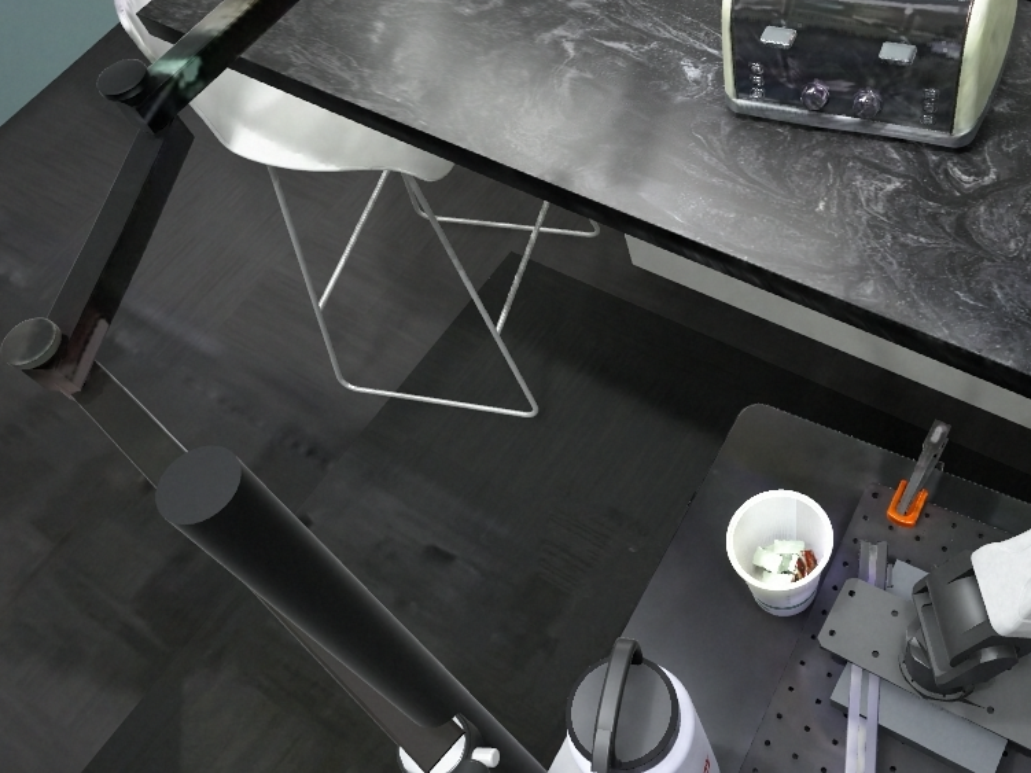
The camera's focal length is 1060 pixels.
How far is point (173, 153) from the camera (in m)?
0.801
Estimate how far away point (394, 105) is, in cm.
129.9
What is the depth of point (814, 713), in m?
0.911
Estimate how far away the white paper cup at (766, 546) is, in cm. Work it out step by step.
True size ≈ 8.7 cm
Opposite edges: (727, 531), (823, 568)
Size in pixels = √((823 − 727)² + (568 − 531)²) = 103 px
Distance = focal length × true size / size in pixels = 1060 × 8.7 / 103 = 89.5 cm
